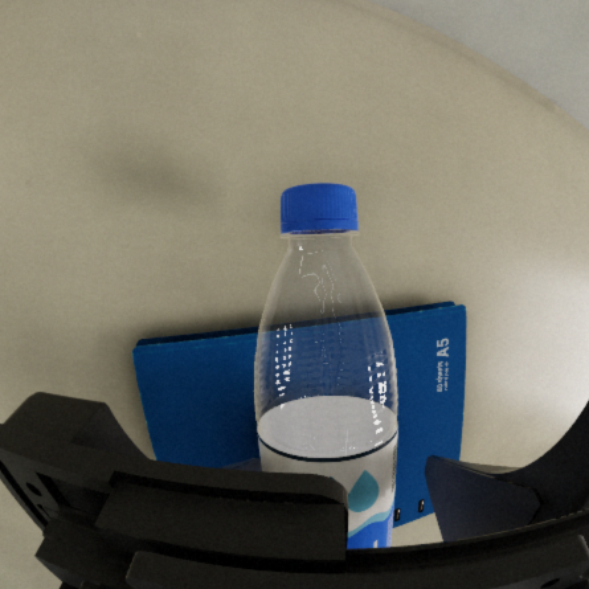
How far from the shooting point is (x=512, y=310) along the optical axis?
0.231 metres

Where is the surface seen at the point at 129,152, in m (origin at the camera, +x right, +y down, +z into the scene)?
(-0.083, -0.069, 0.158)

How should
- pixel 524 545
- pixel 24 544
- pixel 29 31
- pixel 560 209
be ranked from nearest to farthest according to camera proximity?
pixel 524 545 < pixel 29 31 < pixel 24 544 < pixel 560 209

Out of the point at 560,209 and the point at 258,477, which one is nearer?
the point at 258,477

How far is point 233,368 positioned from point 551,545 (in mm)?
160

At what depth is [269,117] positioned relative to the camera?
17.2cm

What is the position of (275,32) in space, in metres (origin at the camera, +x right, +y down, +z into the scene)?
(-0.013, -0.144, 0.164)

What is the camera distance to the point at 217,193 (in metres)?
0.173

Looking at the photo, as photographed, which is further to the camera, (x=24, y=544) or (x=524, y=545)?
(x=24, y=544)

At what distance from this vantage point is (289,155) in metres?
0.178

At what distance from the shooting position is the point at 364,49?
0.177 metres

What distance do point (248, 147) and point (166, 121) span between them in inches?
1.76

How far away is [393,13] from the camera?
0.177 meters

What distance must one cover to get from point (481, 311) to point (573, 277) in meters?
0.119

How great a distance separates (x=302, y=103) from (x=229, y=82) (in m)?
0.040

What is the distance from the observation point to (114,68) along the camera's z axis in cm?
14.8

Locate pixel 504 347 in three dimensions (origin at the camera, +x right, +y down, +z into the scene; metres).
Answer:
(0.155, 0.040, 0.235)

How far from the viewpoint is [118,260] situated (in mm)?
166

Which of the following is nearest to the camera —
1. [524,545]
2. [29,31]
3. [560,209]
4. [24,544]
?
[524,545]

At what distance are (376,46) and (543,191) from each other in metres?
0.166

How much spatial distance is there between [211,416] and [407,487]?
0.447 feet

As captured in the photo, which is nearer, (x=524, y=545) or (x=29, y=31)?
(x=524, y=545)

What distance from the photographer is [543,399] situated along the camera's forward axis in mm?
259
